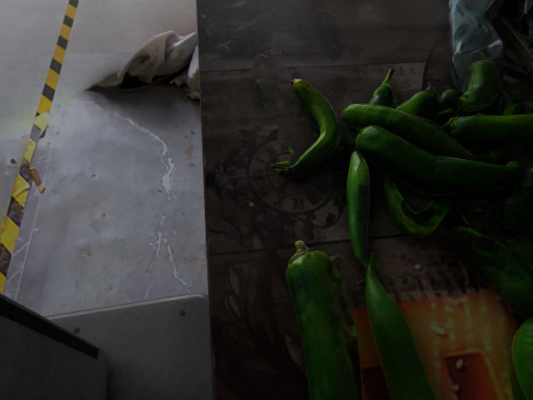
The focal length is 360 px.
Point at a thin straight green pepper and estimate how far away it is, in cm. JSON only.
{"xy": [356, 212], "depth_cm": 26.3}
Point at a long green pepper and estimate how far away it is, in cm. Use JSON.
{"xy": [403, 353], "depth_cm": 20.3}
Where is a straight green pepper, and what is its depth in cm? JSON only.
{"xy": [324, 291], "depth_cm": 19.1}
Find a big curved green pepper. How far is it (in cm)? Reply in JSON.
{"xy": [391, 147], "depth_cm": 27.5}
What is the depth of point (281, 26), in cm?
40.0
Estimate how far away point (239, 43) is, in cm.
38.1
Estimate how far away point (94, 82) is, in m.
1.390
